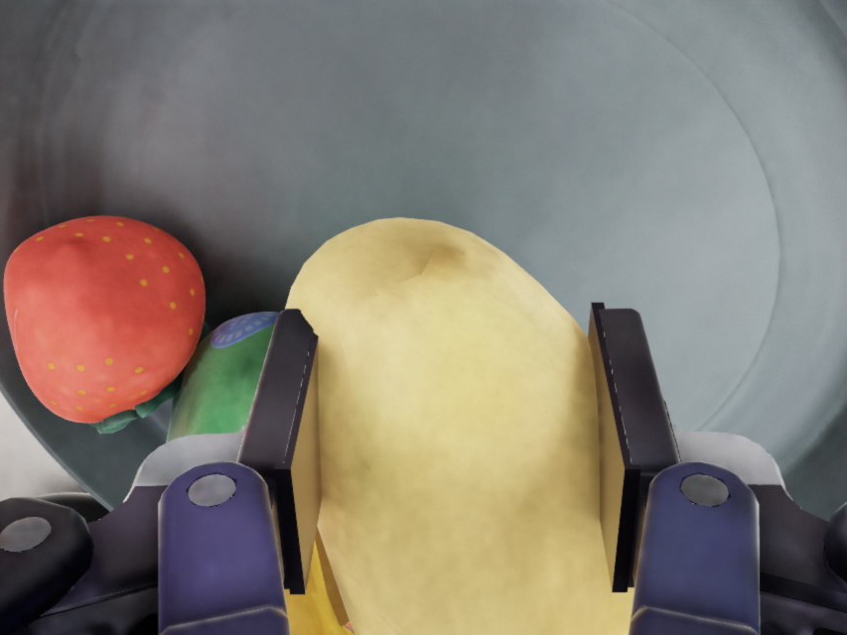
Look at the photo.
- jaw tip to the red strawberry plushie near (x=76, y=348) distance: 122 mm
